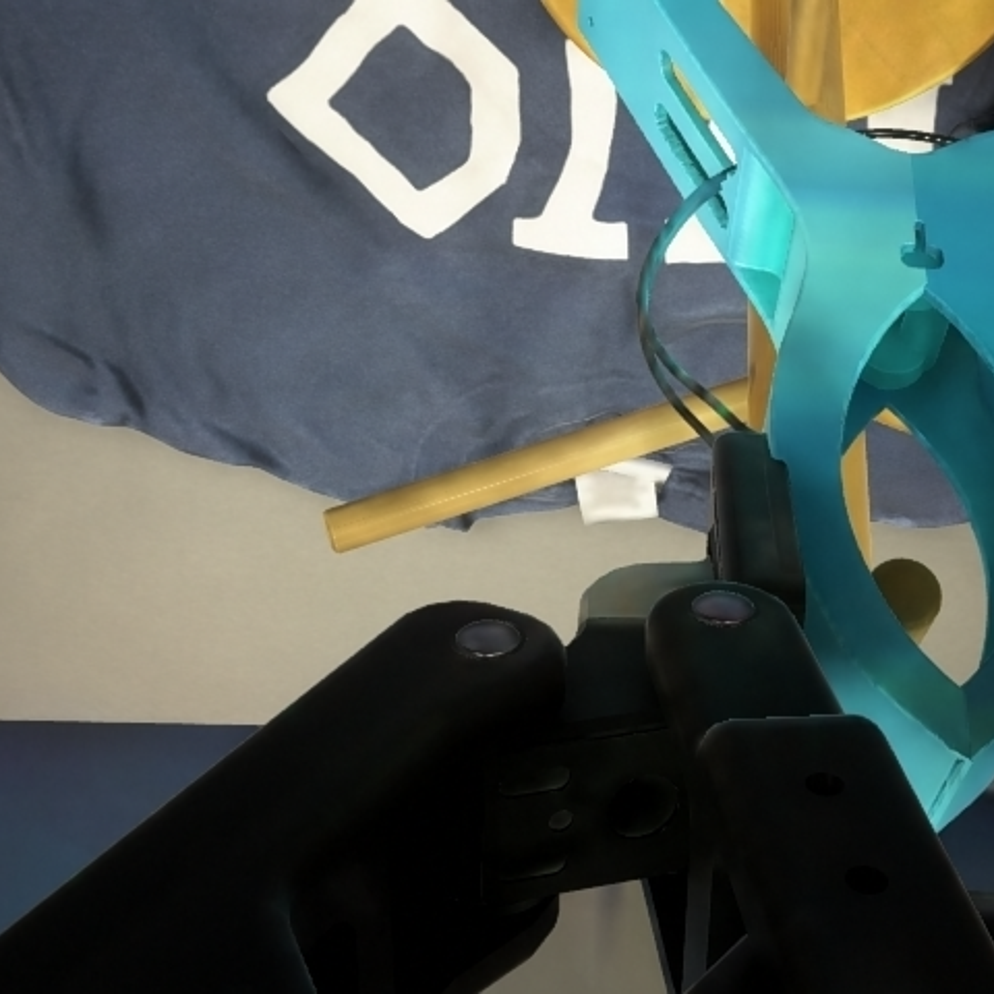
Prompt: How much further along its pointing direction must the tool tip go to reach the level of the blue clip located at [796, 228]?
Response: ~1.8 centimetres

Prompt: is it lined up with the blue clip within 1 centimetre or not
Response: no

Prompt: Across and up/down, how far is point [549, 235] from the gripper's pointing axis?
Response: left by 6.7 centimetres and down by 8.2 centimetres

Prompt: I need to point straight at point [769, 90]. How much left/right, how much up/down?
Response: left by 1.5 centimetres and up by 3.9 centimetres

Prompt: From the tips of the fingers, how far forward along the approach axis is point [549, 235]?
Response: ~40.3 centimetres

